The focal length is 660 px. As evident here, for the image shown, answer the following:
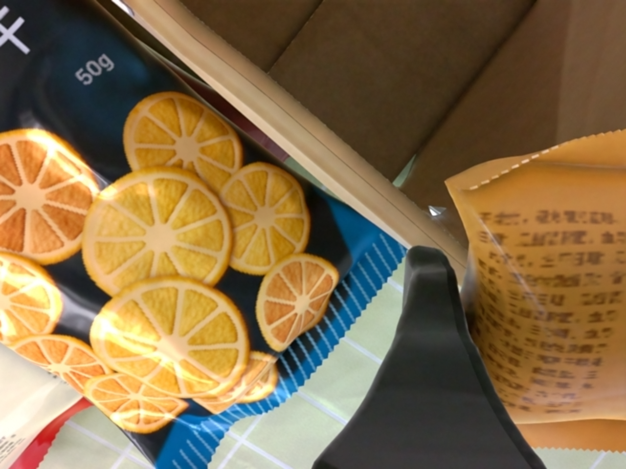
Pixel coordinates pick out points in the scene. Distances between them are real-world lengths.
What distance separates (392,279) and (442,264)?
0.793 feet

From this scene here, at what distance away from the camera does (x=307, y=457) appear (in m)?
0.365

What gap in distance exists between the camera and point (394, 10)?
313 millimetres

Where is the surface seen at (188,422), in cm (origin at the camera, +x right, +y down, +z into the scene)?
(-5.1, 7.8, 27.1)

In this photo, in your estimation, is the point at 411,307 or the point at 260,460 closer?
the point at 411,307

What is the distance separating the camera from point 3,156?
0.220 meters

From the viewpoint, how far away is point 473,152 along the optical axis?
270mm

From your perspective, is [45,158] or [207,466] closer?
[45,158]

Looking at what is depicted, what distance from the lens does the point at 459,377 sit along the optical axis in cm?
7.7

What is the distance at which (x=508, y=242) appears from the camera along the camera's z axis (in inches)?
3.60

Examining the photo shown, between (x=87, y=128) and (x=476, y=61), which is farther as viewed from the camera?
(x=476, y=61)

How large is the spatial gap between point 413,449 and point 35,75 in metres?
0.204

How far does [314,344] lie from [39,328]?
0.333 ft

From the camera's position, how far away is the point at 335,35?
1.021ft

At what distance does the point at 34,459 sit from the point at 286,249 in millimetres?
159

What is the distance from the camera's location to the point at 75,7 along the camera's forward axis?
226 mm

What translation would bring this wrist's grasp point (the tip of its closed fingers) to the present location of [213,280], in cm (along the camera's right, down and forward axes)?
(-8.5, 0.7, 11.2)

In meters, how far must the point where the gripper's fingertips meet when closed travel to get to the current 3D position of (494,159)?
0.131

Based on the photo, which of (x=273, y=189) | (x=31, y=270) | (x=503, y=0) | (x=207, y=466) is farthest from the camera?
(x=503, y=0)

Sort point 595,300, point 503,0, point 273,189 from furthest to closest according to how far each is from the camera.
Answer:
1. point 503,0
2. point 273,189
3. point 595,300

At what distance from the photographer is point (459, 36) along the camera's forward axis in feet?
1.055

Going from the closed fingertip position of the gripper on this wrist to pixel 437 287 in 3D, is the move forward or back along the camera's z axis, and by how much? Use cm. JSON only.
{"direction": "back", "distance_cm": 2.2}

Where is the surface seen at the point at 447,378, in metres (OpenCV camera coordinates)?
(0.016, 0.017, 0.076)

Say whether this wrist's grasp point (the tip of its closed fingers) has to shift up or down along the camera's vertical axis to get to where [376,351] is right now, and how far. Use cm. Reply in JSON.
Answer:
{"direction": "down", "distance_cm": 5.4}

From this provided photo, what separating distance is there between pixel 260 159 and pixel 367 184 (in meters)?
0.107

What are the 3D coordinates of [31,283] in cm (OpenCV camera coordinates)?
(-9.5, 1.6, 22.0)
